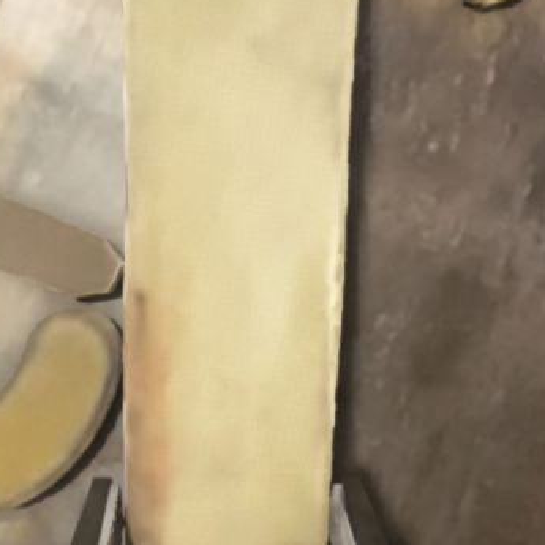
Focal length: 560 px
From the look of it, the surface at (394, 439) is 0.25 m from the camera.
From the look of it, the yellow handled pruning saw at (16, 422) is 0.21 m from the camera.
From the look of it, the surface at (108, 526) is 0.12 m from the camera.
From the look of it, the surface at (217, 473) is 0.13 m from the camera.
From the look of it, the surface at (259, 504) is 0.13 m from the camera.
From the look of it, the surface at (264, 428) is 0.13 m from the camera.
From the look of it, the surface at (326, 409) is 0.13 m from the camera.
